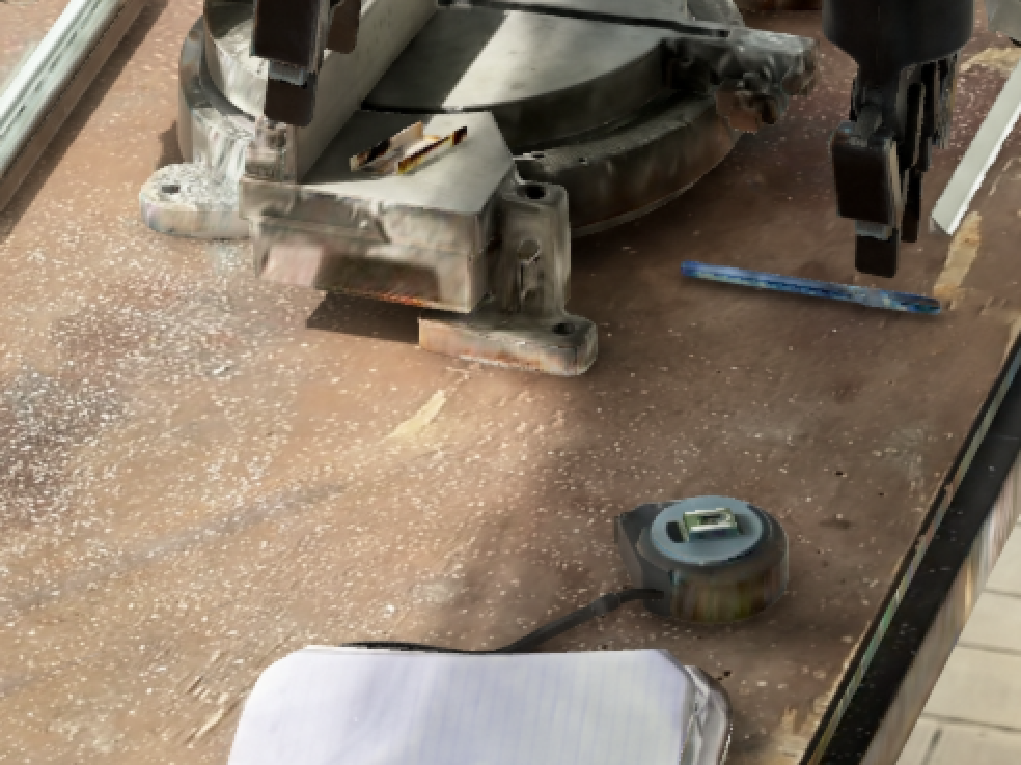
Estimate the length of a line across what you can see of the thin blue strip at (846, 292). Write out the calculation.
Physical span ≈ 13.9 cm
Endpoints: (680, 267), (941, 307)
Span in pixels = √((941 - 680)² + (307 - 267)²) = 264 px
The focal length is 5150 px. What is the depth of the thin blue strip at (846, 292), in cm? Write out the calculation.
Distance = focal length × physical span / span in pixels = 5150 × 13.9 / 264 = 271.2 cm
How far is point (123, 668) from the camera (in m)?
2.364
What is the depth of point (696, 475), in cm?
249.9
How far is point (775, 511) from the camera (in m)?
2.471
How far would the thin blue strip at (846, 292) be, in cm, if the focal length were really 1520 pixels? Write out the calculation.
Distance = focal length × physical span / span in pixels = 1520 × 13.9 / 264 = 80.0 cm
